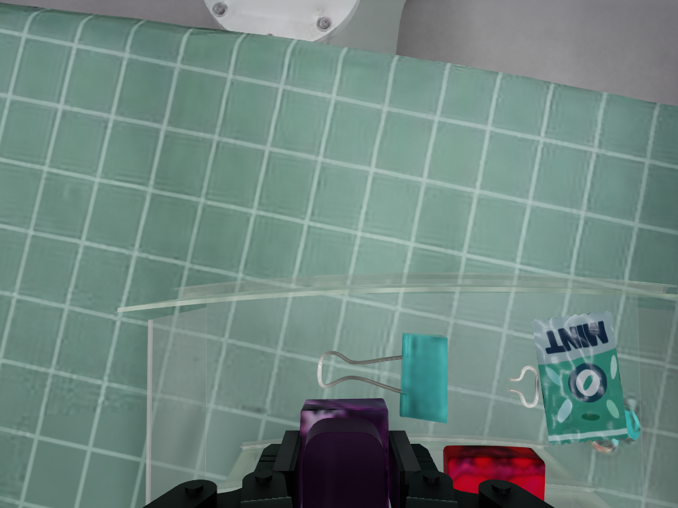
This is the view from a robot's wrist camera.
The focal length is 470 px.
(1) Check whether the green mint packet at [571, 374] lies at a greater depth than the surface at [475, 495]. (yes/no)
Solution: yes
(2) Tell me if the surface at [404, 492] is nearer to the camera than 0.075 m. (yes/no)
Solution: no
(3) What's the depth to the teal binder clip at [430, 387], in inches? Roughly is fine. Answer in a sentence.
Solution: Relative to the camera, the teal binder clip at [430, 387] sits at a depth of 8 in.
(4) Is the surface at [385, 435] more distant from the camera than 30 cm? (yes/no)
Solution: no
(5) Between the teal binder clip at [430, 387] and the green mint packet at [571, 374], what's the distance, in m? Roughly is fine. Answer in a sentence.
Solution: The distance separating the teal binder clip at [430, 387] and the green mint packet at [571, 374] is roughly 0.06 m.
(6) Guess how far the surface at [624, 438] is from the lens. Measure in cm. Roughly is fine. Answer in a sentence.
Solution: The camera is separated from the surface at [624, 438] by 19 cm.
